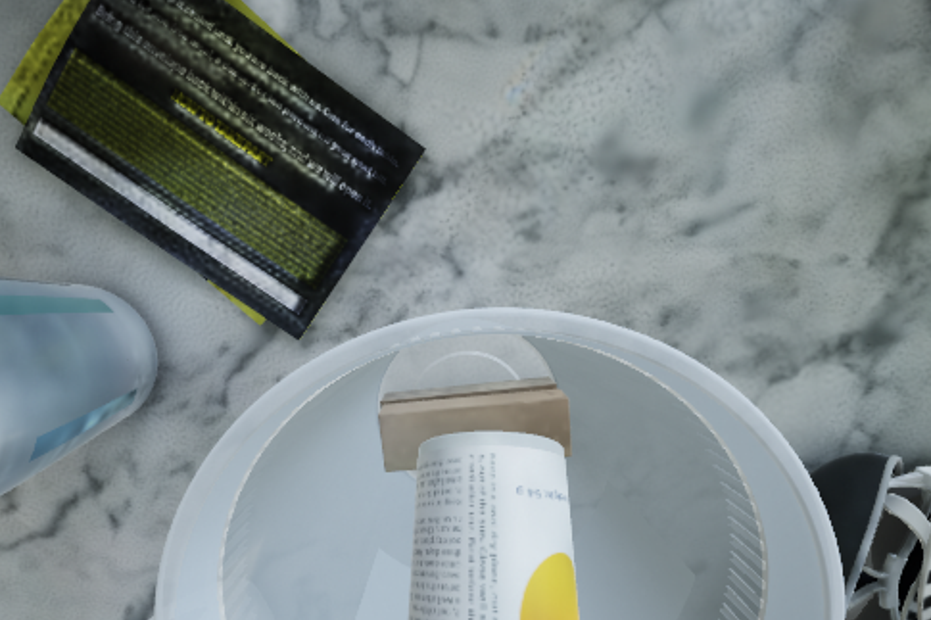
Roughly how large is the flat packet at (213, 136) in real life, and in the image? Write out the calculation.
Real size ~ 14.3 cm
Edge pixels: (67, 37), (364, 239)
Size in pixels = sqrt((364 - 67)**2 + (239 - 37)**2) = 359 px
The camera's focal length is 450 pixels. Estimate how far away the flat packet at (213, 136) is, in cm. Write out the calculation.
Distance = focal length * real size / size in pixels = 450 * 14.3 / 359 = 17.9 cm
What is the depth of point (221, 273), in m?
0.20
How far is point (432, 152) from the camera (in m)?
0.20
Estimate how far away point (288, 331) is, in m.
0.20
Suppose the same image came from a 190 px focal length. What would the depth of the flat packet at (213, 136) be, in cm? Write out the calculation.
Distance = focal length * real size / size in pixels = 190 * 14.3 / 359 = 7.6 cm
